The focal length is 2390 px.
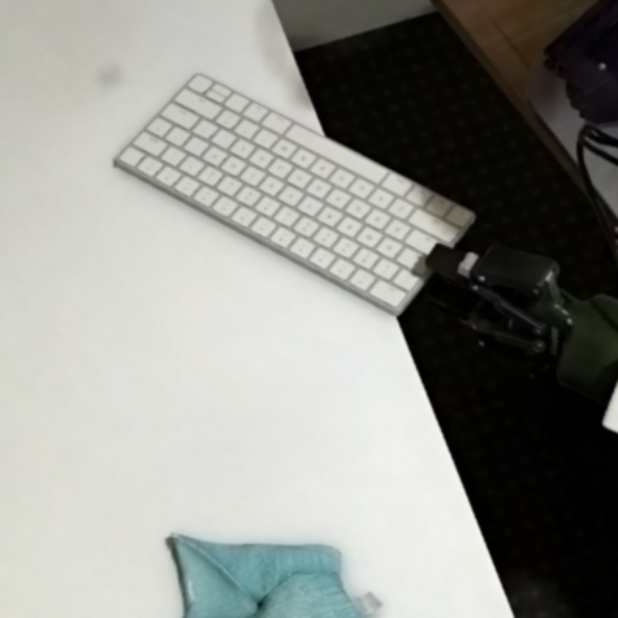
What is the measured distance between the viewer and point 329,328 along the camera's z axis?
6.064 feet

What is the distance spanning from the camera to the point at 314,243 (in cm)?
188.4

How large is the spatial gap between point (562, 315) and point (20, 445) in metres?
0.421

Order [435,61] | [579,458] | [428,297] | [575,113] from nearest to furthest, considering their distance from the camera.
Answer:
[428,297] → [575,113] → [579,458] → [435,61]

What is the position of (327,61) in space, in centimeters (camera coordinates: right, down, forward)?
(2.4, -33.1, 319.5)

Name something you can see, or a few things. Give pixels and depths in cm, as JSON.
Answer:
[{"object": "white keyboard", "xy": [229, 138], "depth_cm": 195.1}]

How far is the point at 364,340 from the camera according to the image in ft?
6.037

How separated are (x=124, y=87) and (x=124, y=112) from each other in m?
0.027

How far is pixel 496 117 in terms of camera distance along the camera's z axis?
122.91 inches

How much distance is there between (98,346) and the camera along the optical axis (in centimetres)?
185.4

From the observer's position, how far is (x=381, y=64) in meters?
3.186

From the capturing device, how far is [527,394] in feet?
9.099

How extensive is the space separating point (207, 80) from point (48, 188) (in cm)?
16.4

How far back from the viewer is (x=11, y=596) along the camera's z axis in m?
1.738

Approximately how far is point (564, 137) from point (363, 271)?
0.369 m

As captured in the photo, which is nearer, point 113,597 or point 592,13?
point 113,597

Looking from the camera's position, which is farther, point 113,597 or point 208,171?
point 208,171

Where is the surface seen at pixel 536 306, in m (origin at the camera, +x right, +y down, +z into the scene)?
(0.171, -0.002, 1.797)
